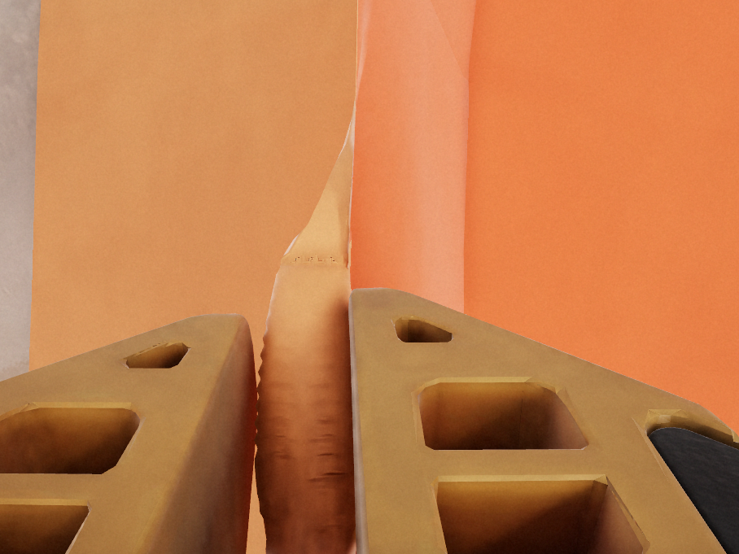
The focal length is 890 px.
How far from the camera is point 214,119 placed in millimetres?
339

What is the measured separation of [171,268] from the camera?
349mm

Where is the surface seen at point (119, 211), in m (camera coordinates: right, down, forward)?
(-0.099, -0.026, 0.350)

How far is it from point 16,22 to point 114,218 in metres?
0.087

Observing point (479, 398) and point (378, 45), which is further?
point (378, 45)

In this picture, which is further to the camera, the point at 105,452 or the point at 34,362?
the point at 34,362

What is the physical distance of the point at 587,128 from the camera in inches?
9.94

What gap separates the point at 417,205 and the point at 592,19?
13.7 centimetres

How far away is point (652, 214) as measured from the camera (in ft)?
0.889

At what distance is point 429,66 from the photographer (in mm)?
157

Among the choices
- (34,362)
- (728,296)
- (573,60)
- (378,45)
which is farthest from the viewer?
(34,362)

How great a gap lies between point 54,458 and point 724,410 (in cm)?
27.9

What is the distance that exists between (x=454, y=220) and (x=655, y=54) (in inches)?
4.14

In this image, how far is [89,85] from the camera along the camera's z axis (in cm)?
34.5

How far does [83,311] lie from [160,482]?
31.9cm

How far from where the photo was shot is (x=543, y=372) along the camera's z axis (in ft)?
0.217

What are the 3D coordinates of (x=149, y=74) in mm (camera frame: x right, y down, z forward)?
(-85, -78, 341)

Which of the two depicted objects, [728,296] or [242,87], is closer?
[728,296]

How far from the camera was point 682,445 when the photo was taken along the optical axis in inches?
2.27

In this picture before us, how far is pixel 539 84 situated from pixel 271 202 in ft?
0.426

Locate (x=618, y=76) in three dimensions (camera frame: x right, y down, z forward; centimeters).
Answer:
(7.2, -5.8, 25.8)

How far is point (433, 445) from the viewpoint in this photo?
70 mm

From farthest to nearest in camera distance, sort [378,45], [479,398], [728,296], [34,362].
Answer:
[34,362] > [728,296] > [378,45] > [479,398]
